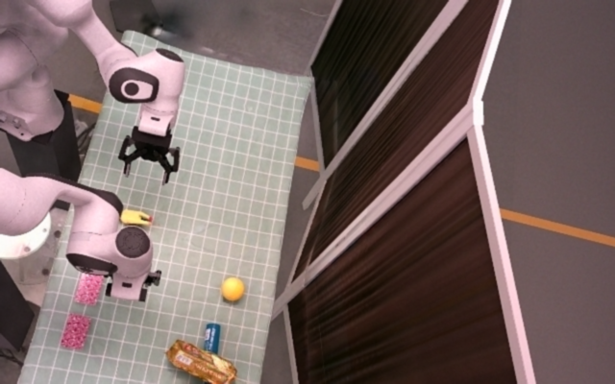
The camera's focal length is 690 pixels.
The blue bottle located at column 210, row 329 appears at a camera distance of 1.84 m.
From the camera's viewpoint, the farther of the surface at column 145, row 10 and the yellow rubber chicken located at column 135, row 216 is the surface at column 145, row 10.
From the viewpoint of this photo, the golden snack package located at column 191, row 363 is 1.77 m away.
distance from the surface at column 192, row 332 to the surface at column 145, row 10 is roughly 1.72 m
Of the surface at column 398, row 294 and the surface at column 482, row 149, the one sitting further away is the surface at column 398, row 294.
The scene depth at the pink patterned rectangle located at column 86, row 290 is 1.84 m.
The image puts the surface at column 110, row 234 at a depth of 1.44 m.
